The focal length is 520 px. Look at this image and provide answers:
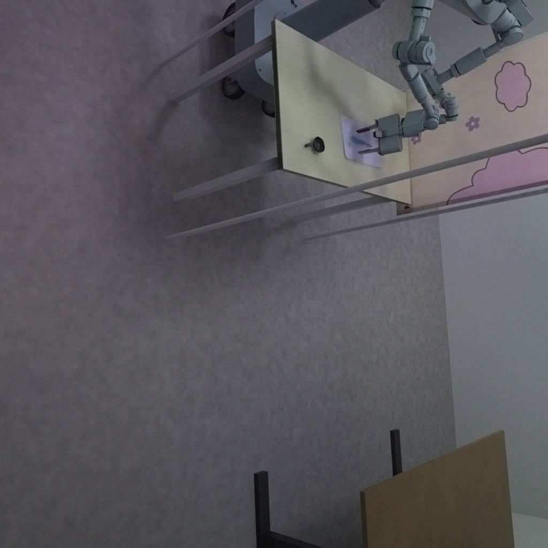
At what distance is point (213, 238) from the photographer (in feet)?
8.691

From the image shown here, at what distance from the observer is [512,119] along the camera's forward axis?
2355 millimetres

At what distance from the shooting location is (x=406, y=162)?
2658mm

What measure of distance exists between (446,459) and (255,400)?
3.318 feet

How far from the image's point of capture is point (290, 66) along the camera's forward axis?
2062 mm

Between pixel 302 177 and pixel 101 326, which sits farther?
pixel 302 177

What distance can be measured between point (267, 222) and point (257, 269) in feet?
0.945

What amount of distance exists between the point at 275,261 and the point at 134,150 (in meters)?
1.007

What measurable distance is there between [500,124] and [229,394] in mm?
1817

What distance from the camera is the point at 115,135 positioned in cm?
230.7

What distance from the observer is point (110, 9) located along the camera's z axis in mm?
2358

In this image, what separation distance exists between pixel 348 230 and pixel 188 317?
3.441 feet

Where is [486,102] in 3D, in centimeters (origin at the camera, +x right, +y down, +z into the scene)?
(99.7, -80.4, 244.7)

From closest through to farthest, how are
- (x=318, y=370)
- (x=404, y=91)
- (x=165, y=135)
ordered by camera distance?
1. (x=165, y=135)
2. (x=404, y=91)
3. (x=318, y=370)

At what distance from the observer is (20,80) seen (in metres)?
2.032

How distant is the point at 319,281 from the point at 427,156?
1.002 meters

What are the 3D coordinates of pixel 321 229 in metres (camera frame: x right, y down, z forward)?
(0.303, -0.279, 3.301)

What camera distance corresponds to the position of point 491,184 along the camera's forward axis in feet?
7.855

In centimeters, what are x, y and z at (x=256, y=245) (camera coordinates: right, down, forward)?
(-9.8, -15.4, 286.4)

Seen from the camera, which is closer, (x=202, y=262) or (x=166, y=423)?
(x=166, y=423)

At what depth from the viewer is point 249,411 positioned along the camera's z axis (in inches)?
106.32

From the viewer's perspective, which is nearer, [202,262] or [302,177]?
[202,262]

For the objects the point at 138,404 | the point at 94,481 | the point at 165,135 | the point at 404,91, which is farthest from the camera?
the point at 404,91
